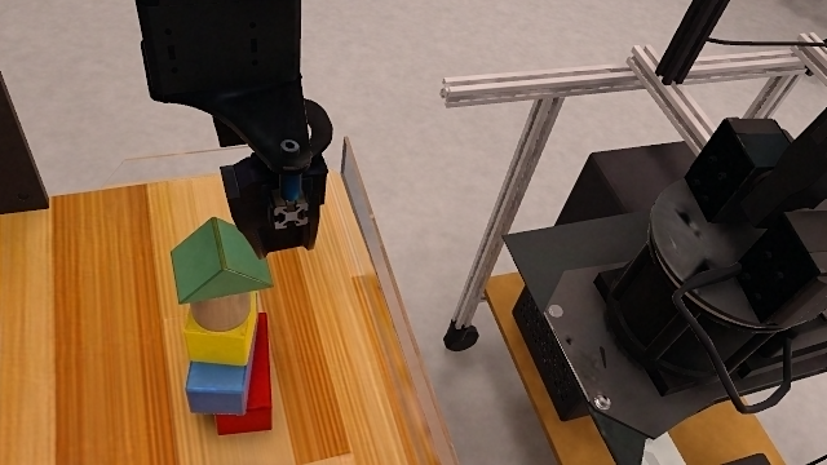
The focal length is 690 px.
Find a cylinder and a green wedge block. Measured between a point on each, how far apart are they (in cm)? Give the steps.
Cylinder: at (228, 315), depth: about 31.7 cm
Green wedge block: at (217, 242), depth: about 29.7 cm
Difference in the image plane: about 3.4 cm
Depth difference = 31.7 - 29.7 = 2.0 cm
Distance = sqrt(difference in the image plane^2 + depth difference^2) = sqrt(3.4^2 + 2.0^2) = 3.9 cm
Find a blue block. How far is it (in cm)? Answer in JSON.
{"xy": [213, 382], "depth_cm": 34.3}
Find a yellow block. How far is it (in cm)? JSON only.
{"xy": [224, 350], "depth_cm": 33.7}
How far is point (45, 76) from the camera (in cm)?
129.5
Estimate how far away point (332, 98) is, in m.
1.38
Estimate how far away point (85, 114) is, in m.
1.25
